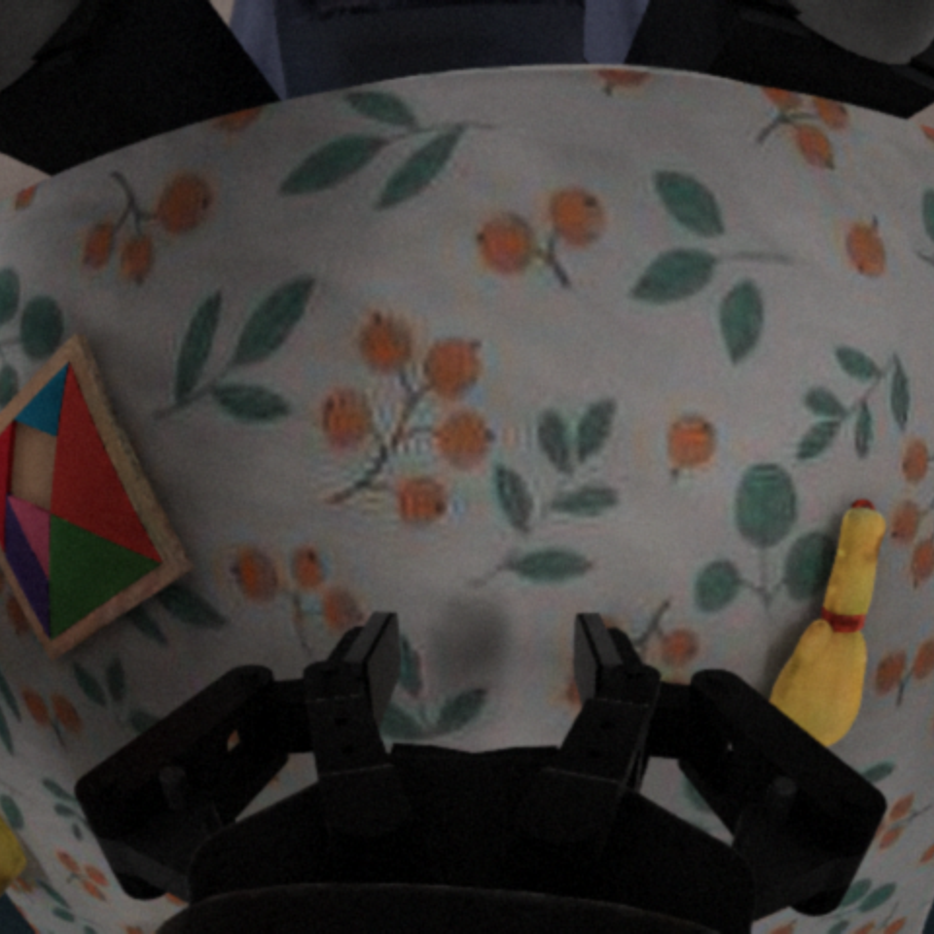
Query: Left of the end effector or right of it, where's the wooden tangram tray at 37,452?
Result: left
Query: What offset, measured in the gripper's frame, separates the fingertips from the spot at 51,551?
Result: 21.2 centimetres to the left, then 0.9 centimetres up, then 4.0 centimetres forward
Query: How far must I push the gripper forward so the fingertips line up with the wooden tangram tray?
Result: 4.4 centimetres
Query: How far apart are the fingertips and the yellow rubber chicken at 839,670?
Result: 15.3 centimetres
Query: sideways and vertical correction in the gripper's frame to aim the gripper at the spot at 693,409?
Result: 8.0 centimetres to the right, then 7.1 centimetres up
